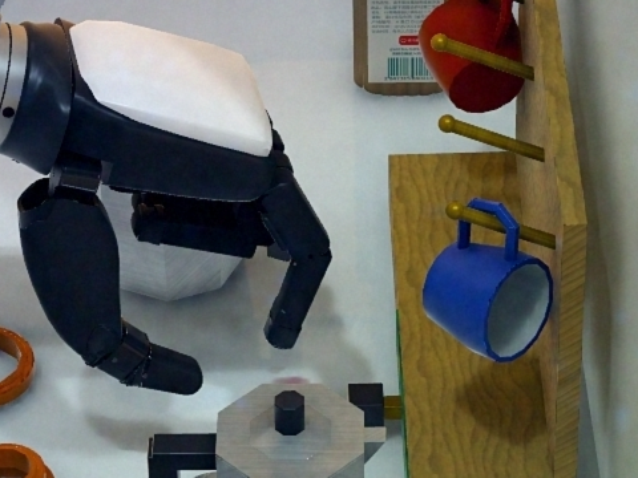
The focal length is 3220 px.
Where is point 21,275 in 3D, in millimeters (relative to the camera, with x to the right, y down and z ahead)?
(-143, 18, 1557)

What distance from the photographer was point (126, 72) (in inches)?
53.09

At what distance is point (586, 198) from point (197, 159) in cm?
19.8

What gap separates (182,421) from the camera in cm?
147.3

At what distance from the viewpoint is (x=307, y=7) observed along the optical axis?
172.9 centimetres

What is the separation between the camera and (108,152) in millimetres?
1346

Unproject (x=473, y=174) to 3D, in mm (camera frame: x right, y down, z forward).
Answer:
(75, -31, 1562)

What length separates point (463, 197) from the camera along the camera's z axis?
154.8 centimetres

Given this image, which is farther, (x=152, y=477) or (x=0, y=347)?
(x=0, y=347)

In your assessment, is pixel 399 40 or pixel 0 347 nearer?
pixel 0 347

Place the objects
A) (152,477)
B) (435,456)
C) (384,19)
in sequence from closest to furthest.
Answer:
(152,477) < (435,456) < (384,19)

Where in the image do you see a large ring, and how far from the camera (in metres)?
(9, 389), 1.477 metres

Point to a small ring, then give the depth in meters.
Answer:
(3, 456), 1.431 meters

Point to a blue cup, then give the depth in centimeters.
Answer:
(491,316), 137.7 centimeters

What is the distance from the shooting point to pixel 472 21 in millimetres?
1488

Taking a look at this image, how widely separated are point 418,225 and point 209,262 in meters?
0.101

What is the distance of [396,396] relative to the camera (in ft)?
4.765

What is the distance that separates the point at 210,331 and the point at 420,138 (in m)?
0.181

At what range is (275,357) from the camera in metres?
1.506

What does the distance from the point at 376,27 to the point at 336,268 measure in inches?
5.81
